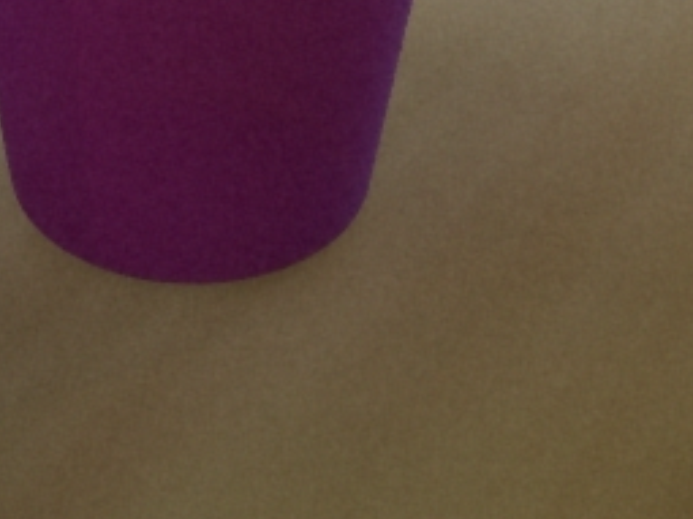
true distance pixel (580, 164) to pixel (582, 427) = 2.5 inches.
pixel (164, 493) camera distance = 13.3 inches.
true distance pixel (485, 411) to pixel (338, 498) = 1.1 inches.
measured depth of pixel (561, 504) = 13.4 inches.
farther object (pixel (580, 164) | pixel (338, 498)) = Pixel (580, 164).
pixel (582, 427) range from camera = 13.9 inches.
